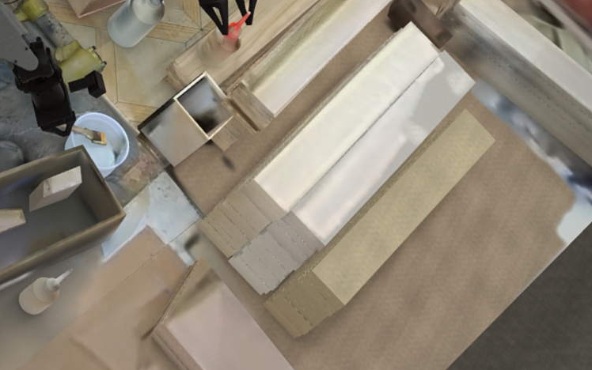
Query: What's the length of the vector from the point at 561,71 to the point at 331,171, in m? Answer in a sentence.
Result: The vector from the point at 561,71 to the point at 331,171 has a length of 0.81 m.
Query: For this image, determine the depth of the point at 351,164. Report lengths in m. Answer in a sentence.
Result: In camera coordinates, the point at 351,164 has a depth of 3.88 m.
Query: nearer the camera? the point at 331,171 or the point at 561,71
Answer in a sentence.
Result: Comparing the point at 331,171 and the point at 561,71, the smaller distance from the camera belongs to the point at 331,171.
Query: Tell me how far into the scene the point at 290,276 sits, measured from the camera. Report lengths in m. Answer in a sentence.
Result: The distance from the camera to the point at 290,276 is 4.01 m.
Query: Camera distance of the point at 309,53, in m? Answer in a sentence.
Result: The camera sees the point at 309,53 at a depth of 3.96 m.
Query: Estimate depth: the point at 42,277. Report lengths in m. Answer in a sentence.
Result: Seen from the camera, the point at 42,277 lies at a depth of 3.67 m.
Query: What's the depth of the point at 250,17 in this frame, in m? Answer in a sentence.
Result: Along the camera's viewing axis, the point at 250,17 is 3.99 m out.
